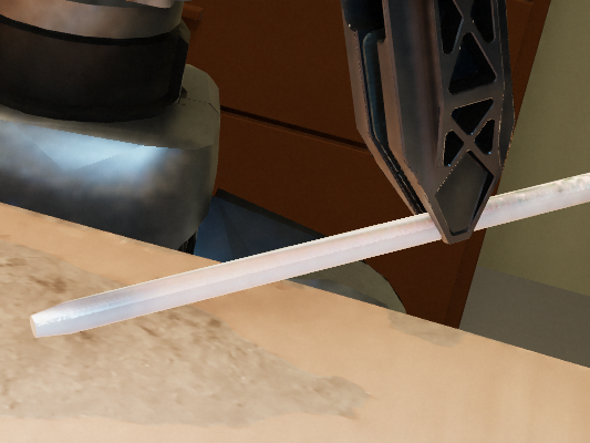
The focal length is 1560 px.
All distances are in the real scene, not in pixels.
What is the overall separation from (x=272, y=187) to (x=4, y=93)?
152.4 cm

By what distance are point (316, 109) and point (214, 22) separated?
175 millimetres

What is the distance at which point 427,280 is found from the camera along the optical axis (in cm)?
209.5

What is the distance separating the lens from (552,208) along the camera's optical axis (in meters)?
0.375

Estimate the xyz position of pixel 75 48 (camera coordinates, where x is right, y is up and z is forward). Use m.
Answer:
(-0.079, 0.063, 0.563)

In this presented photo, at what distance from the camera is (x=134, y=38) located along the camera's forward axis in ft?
1.892

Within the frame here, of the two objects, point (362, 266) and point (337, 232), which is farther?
point (337, 232)

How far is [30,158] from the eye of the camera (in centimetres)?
56.7

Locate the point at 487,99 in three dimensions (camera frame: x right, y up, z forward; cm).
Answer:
(4.2, 2.6, 33.7)

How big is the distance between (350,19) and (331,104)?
5.556ft

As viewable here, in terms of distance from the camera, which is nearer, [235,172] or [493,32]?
[493,32]

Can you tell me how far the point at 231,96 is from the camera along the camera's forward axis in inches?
81.18

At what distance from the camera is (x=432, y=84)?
333mm

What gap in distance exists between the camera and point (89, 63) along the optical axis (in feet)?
1.861

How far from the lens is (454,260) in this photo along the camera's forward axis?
81.82 inches

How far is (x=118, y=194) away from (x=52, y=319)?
0.246 meters

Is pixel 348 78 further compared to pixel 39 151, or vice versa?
pixel 348 78

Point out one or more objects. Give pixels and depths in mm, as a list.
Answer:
- thin metal rod (188, 289): 339 mm
